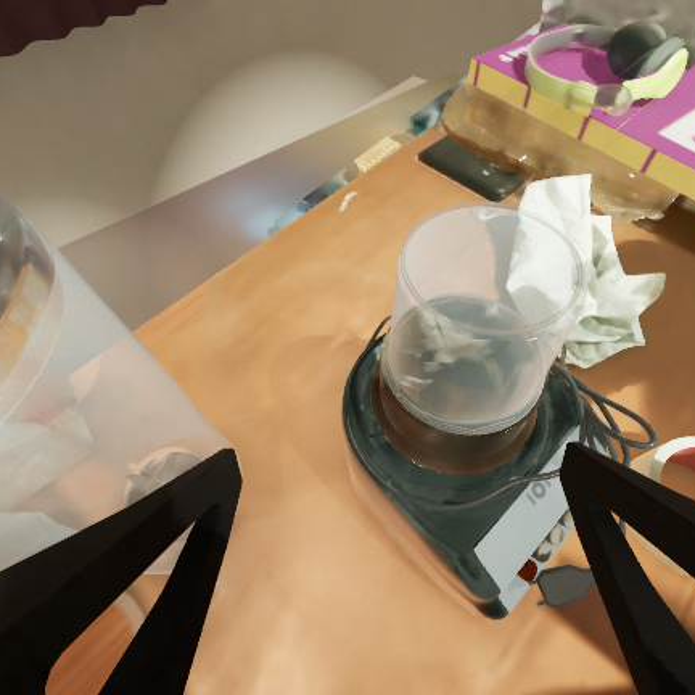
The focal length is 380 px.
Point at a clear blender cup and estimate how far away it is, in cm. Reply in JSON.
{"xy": [459, 277], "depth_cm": 13.6}
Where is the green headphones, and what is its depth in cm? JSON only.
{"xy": [645, 58], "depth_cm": 46.2}
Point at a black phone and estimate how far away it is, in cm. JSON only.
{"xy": [465, 164], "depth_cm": 54.6}
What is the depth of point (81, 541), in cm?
6.4
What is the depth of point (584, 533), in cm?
9.8
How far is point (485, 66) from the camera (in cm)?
51.1
